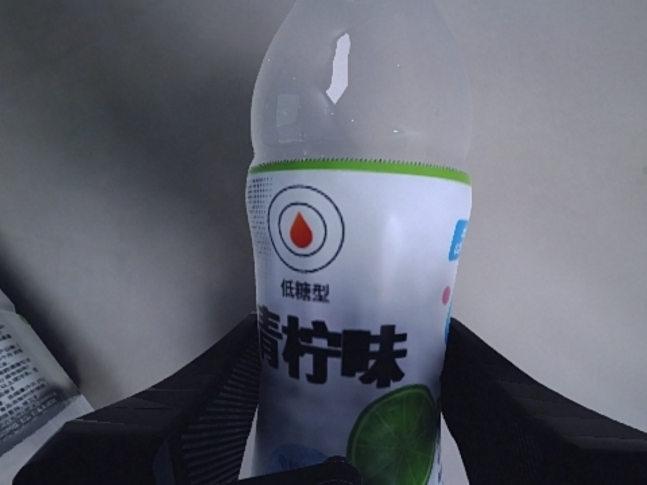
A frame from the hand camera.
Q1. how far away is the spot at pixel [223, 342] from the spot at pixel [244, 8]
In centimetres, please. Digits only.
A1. 16

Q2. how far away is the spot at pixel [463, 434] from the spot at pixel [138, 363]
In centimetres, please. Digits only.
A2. 16

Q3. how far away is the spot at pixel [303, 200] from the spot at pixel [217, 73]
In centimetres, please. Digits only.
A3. 13

